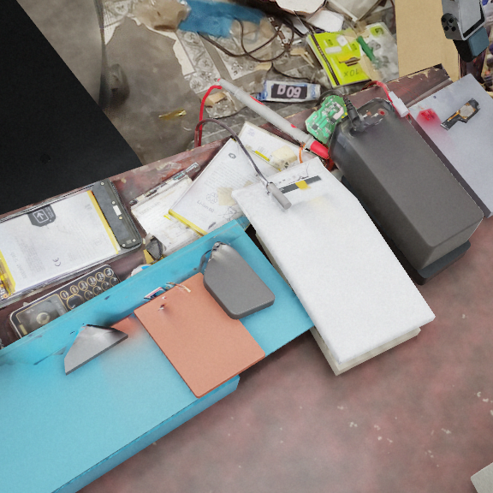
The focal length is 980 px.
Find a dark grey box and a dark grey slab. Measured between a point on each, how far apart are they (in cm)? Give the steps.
Dark grey box: at (431, 216), depth ≈ 83.8 cm
Dark grey slab: at (228, 278), depth ≈ 80.9 cm
Gap across the image ≈ 18.0 cm
Depth gap = 83.8 − 80.9 = 2.9 cm
Distance = √(gap across the image² + depth gap²) = √(18.0² + 2.9²) = 18.2 cm
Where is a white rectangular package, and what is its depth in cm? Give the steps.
Position in the image: (320, 217)
Opposite edges: (279, 172), (387, 341)
Size in the image = √((387 − 279)² + (341 − 172)²) = 201 px
True size ≈ 17.8 cm
Distance = focal length × true size ÷ size in the image = 980 × 17.8 ÷ 201 = 86.8 cm
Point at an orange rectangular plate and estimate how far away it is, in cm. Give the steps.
Position in the image: (222, 341)
Opposite edges: (165, 356), (225, 312)
Size in the image = √((225 − 165)² + (356 − 312)²) = 74 px
True size ≈ 6.1 cm
Distance = focal length × true size ÷ size in the image = 980 × 6.1 ÷ 74 = 80.8 cm
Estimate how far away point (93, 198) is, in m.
0.85
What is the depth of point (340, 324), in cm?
79.7
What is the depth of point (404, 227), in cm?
84.4
